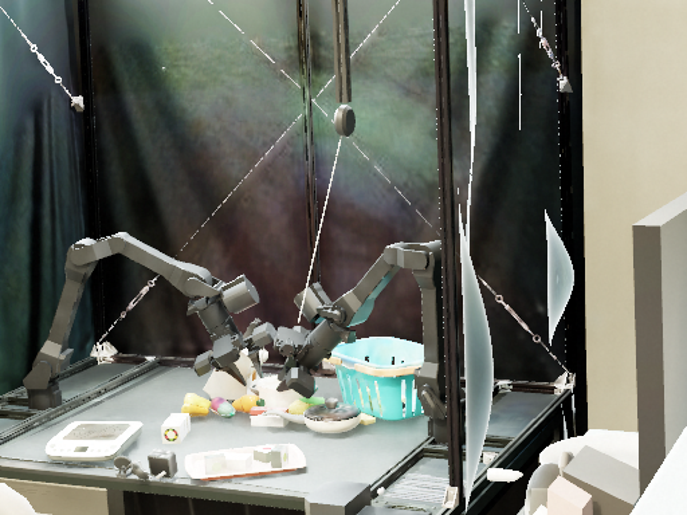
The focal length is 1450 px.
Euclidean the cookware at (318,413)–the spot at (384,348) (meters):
0.31
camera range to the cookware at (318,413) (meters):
2.95
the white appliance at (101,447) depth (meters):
2.83
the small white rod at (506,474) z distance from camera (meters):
1.98
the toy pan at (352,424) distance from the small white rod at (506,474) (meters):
0.99
